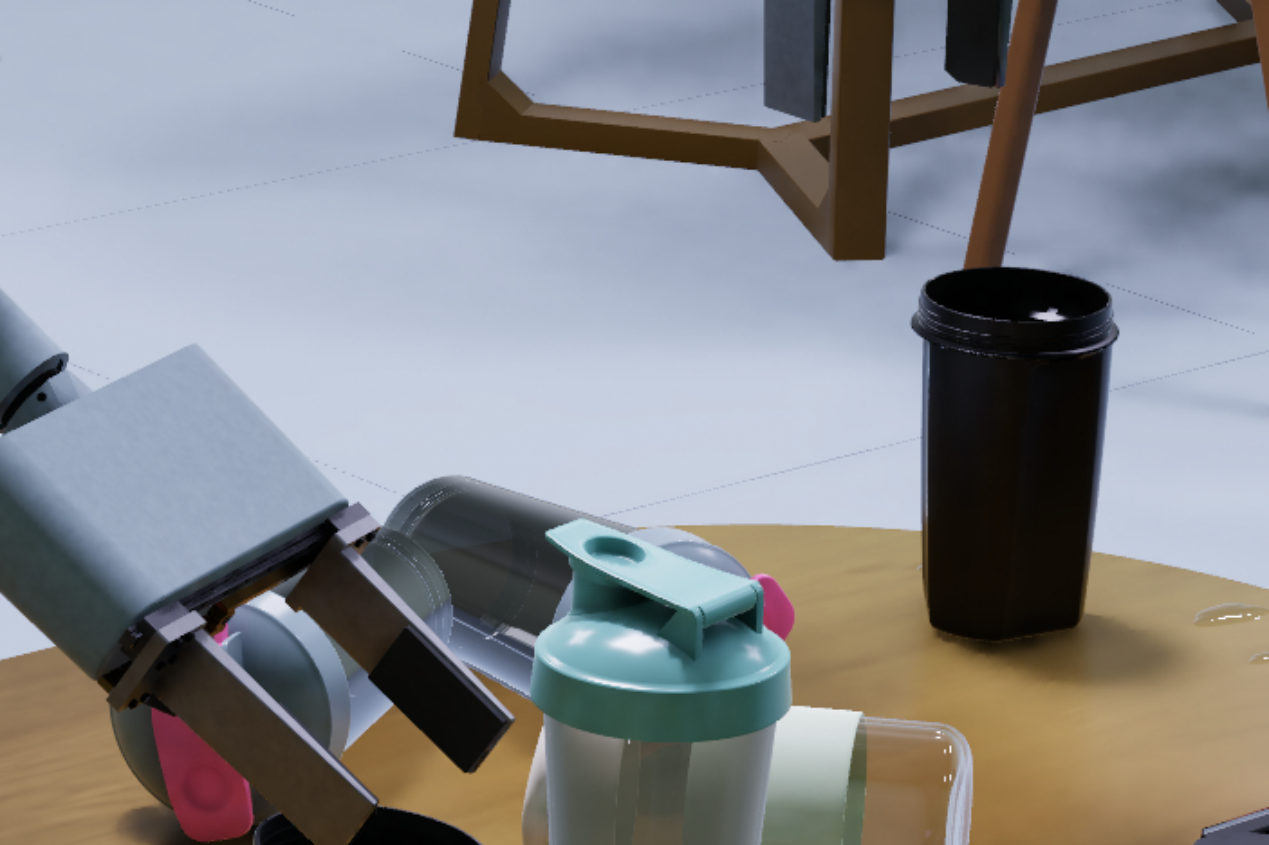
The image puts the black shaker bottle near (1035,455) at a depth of 2.9 meters.
